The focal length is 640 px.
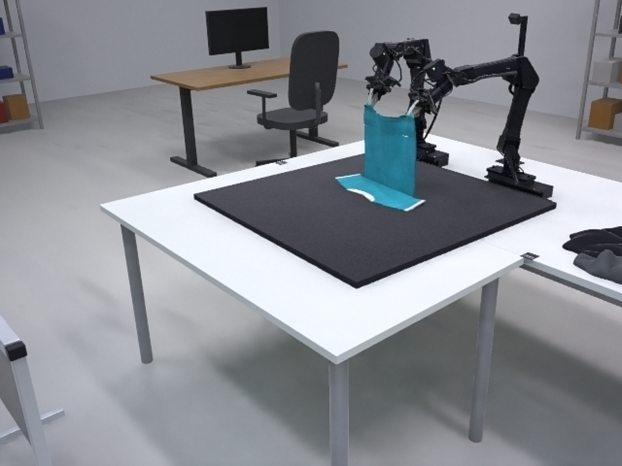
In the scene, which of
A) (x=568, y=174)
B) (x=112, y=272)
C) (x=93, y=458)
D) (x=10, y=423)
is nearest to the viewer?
(x=93, y=458)

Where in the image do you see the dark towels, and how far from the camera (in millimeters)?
(614,250), 1946 millimeters

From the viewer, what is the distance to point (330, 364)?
1.627 m

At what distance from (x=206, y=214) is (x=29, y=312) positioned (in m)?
1.369

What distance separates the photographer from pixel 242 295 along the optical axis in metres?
1.803

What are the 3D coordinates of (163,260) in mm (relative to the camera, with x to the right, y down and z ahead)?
(-847, 159, 3706)

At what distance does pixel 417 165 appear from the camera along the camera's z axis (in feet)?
9.211

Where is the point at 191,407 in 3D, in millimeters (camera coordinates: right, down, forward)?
(-459, 673, 2483)

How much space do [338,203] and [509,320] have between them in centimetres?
115.5

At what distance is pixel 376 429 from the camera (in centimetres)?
233.5

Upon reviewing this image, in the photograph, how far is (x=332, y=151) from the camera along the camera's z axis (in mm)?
3114

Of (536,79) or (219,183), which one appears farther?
(219,183)

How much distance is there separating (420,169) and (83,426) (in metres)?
1.690

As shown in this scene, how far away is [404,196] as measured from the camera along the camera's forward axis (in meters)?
2.415

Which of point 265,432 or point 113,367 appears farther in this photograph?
point 113,367

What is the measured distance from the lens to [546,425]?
2.328m

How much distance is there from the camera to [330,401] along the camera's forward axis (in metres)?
1.675

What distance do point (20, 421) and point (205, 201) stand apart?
1073 millimetres
